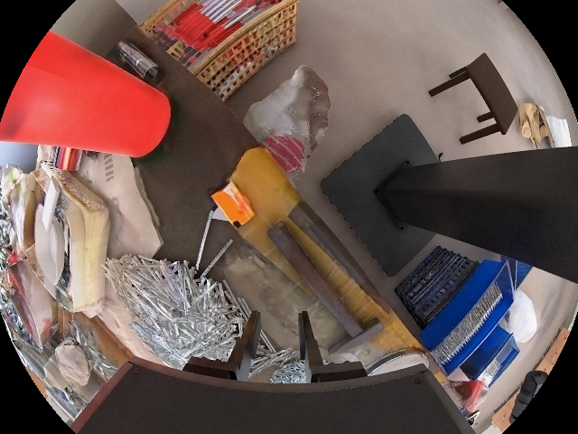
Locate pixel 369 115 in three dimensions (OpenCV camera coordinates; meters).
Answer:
(0.318, -0.400, 0.716)

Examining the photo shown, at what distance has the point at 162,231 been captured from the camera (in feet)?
0.676

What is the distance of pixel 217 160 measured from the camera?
19.8cm

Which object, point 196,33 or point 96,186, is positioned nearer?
point 96,186

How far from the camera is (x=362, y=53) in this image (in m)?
0.678

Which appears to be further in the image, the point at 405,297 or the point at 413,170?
the point at 405,297

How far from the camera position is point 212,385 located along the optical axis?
6.6 cm

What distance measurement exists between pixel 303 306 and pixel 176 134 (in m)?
0.236

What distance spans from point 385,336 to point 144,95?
0.382 m

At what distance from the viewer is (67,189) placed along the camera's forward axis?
16.1 centimetres

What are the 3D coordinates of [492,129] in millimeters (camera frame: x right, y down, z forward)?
(826, -353, 507)

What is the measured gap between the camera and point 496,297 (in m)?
0.465

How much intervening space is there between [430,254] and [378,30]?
1086 millimetres

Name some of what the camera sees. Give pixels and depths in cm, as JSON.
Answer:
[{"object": "black slotted crate", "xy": [449, 273], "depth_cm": 61.3}, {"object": "dark brown hammer", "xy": [301, 263], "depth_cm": 19.9}, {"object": "low stool", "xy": [474, 69], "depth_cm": 41.6}, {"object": "tan slotted basket", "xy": [232, 43], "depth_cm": 44.6}]

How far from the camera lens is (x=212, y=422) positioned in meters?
0.046

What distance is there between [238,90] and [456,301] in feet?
3.556

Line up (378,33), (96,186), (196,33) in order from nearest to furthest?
(96,186)
(196,33)
(378,33)

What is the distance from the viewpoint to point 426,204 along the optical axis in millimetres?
457
